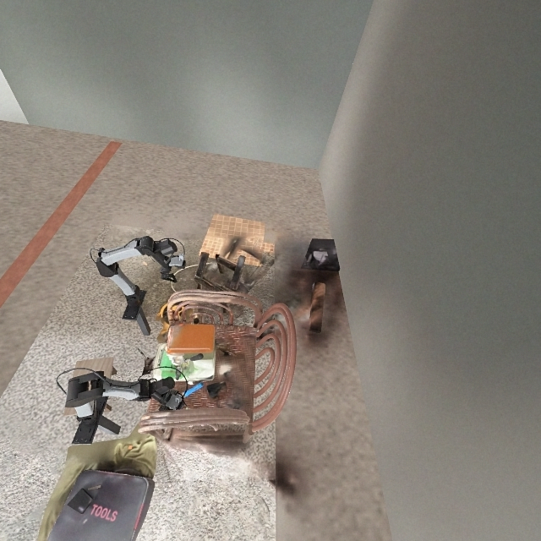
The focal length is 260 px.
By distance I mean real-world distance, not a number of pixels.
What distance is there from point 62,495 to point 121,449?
29.2 cm

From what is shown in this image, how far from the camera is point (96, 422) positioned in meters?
1.227

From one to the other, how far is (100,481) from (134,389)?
25.32 inches

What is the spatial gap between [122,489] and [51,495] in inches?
15.44

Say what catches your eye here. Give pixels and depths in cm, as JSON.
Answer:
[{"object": "black block", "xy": [81, 500], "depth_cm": 123.3}, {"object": "dark stool", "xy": [239, 265], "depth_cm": 194.0}, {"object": "dark grey case", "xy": [120, 505], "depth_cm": 126.6}]

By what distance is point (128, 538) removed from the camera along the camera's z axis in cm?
120.3

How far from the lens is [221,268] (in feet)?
7.334

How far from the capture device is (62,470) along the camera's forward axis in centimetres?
141.0

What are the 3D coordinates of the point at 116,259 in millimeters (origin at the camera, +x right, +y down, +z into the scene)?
(-740, -55, 1270)

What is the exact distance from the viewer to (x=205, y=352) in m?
1.225

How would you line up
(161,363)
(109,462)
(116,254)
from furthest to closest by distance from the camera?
(109,462) > (161,363) > (116,254)

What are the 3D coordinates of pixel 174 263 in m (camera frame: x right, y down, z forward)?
(-0.491, -0.037, 1.355)

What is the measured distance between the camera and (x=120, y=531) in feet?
3.978

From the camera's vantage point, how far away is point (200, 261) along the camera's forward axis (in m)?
1.928

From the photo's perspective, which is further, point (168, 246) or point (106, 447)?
point (106, 447)

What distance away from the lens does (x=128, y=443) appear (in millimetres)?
1514

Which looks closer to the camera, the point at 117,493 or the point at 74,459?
the point at 117,493

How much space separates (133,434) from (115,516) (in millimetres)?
370
